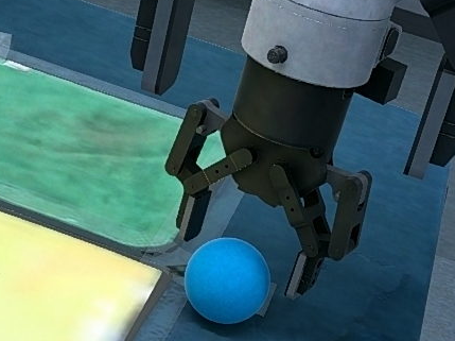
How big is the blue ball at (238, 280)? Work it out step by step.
True size ≈ 6.1 cm
Edge pixels: (184, 280), (270, 280)
Size in pixels = 270 - 184 = 86 px
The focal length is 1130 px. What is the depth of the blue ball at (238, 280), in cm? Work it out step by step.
Distance from the camera = focal length · true size / size in pixels = 1130 · 6.1 / 86 = 80.2 cm
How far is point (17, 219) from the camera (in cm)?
87.1
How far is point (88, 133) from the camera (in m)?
1.038
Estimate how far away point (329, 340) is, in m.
0.836
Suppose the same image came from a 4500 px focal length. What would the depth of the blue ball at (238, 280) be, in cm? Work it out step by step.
Distance from the camera = focal length · true size / size in pixels = 4500 · 6.1 / 86 = 319.2 cm
